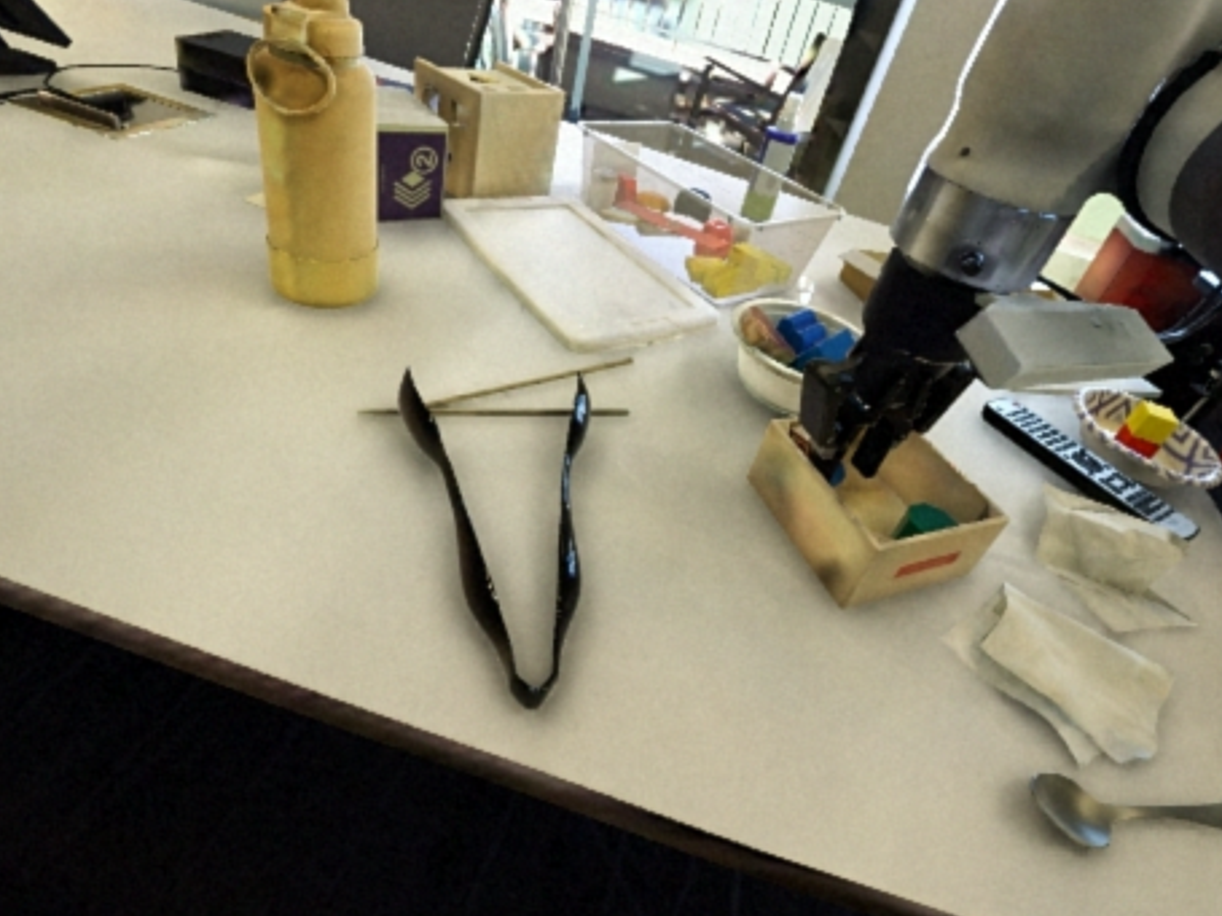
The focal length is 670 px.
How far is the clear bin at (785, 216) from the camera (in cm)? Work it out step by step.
Physical size ≈ 32.9 cm
Edge pixels: (583, 154), (805, 269)
Size in pixels = sqrt((805 - 583)^2 + (269 - 154)^2) = 250 px
Depth = focal length * physical size / size in pixels = 670 * 32.9 / 250 = 88.2 cm
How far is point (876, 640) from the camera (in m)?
0.45
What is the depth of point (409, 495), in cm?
45.6
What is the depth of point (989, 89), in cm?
33.3
